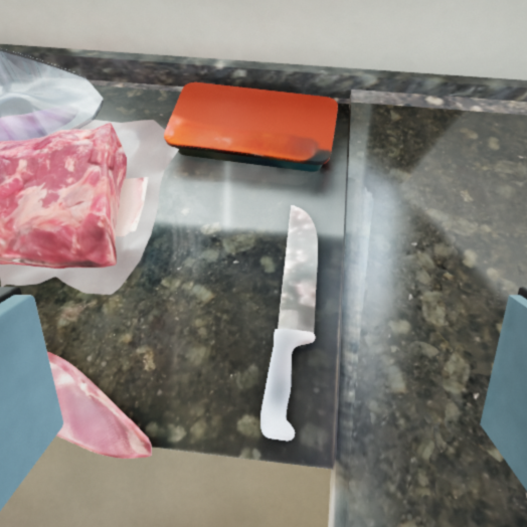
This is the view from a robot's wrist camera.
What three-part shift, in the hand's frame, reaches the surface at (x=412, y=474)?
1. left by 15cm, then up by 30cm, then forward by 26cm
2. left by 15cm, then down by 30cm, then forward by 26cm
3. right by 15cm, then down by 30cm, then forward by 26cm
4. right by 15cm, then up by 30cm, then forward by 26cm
3
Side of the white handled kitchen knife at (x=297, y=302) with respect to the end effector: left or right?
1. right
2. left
1
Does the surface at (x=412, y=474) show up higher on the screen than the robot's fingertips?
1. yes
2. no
2
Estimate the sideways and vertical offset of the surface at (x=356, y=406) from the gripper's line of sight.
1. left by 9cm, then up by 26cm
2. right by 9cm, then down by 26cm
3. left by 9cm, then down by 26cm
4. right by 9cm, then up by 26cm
2
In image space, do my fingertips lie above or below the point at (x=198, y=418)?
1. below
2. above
2
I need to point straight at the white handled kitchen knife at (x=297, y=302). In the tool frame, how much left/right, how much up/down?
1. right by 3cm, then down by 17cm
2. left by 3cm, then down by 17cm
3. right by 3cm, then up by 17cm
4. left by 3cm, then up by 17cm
1
